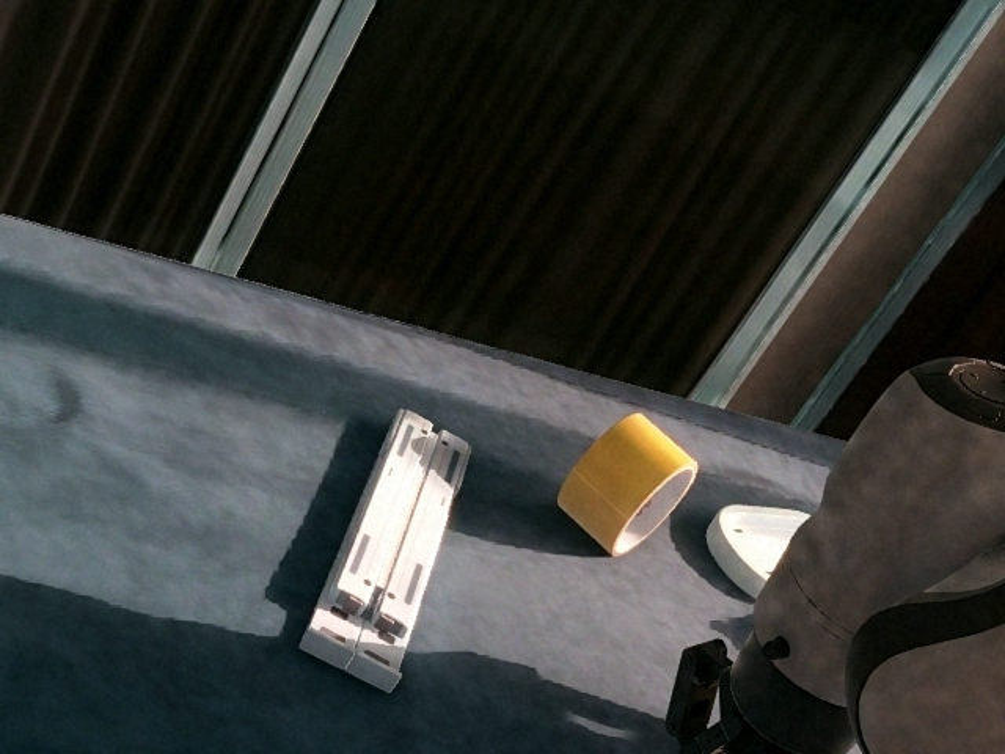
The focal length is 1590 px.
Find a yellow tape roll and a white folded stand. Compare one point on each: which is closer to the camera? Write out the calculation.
Yellow tape roll: pixel (643, 462), depth ≈ 110.3 cm
White folded stand: pixel (372, 591), depth ≈ 95.2 cm
Compare the depths: 95.2 < 110.3
Answer: white folded stand
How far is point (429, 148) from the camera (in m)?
1.36
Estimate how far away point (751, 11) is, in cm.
133.2
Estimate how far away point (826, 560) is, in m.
0.76
